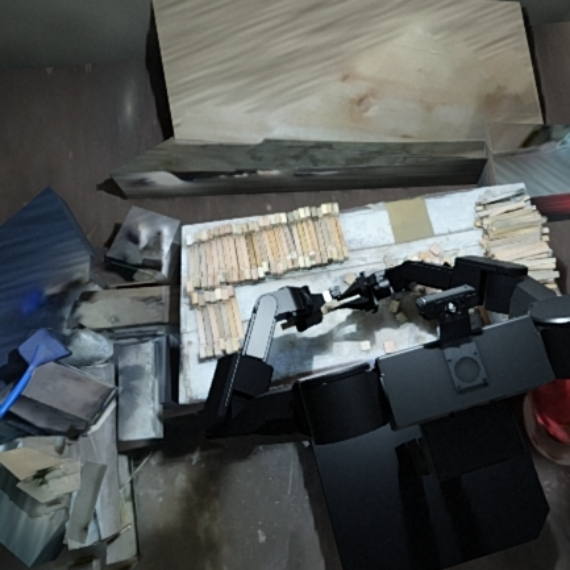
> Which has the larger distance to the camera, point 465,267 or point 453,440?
point 465,267
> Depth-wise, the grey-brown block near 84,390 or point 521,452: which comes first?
point 521,452
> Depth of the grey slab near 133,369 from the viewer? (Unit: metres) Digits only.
1.92
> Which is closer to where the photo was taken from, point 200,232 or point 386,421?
point 386,421
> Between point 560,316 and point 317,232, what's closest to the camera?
point 560,316
